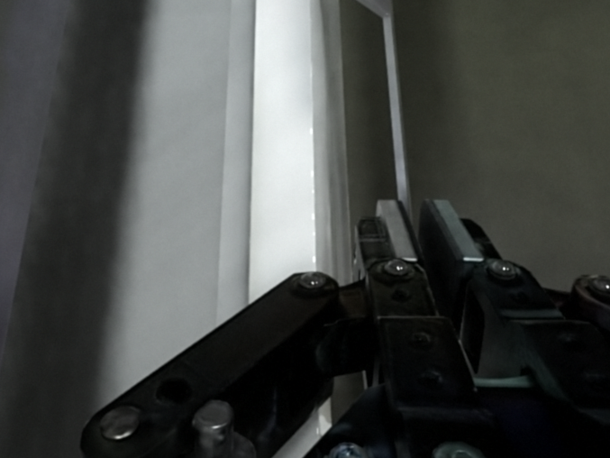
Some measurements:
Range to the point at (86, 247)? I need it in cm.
Approximately 32.2 centimeters

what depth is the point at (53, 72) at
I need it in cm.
Approximately 17.0 centimeters

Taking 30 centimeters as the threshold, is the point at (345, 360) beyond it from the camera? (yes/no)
No

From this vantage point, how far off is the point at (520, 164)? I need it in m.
Approximately 1.061 meters

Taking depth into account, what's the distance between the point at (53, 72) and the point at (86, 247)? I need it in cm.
Approximately 16.9 centimeters

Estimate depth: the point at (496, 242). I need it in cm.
Approximately 102.4 centimeters

